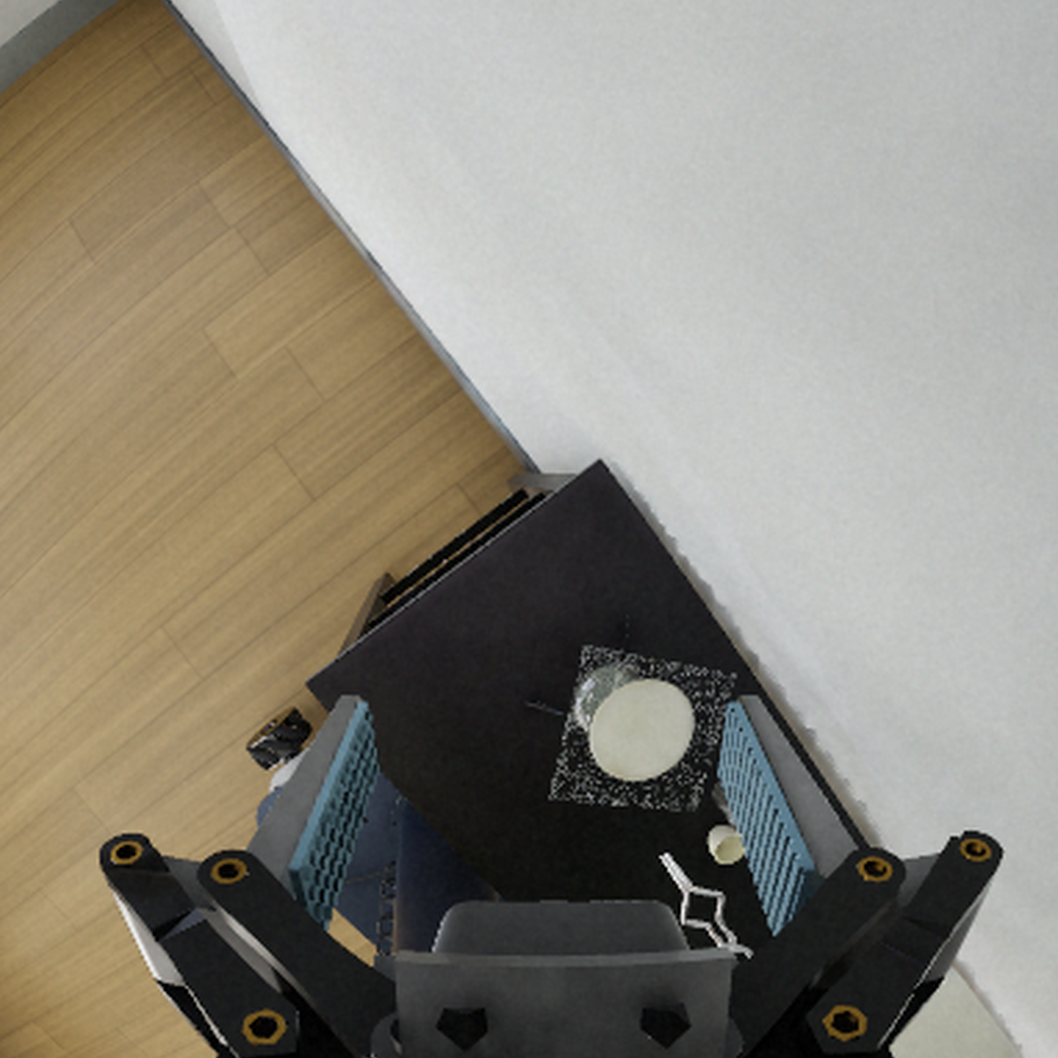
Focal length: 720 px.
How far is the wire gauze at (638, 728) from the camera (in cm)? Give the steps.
Actual span ≈ 10.8 cm
Endpoints: (584, 750), (692, 707)
Apparent span = √((692 - 584)² + (750 - 707)²) = 116 px
Distance = focal length · actual span / apparent span = 720 · 10.8 / 116 = 67.0 cm
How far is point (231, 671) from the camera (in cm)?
143.1
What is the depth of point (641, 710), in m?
0.637
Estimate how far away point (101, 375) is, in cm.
135.8
